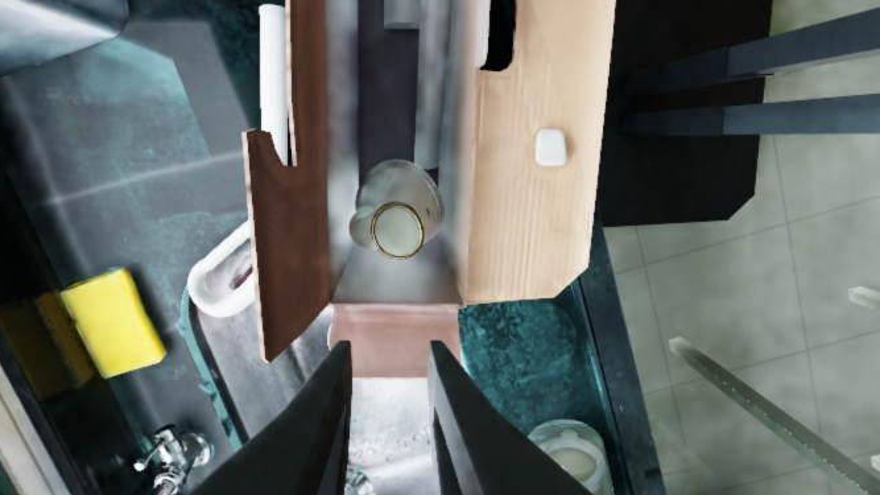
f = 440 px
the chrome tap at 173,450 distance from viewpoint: 0.496 meters
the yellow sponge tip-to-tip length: 0.111 meters
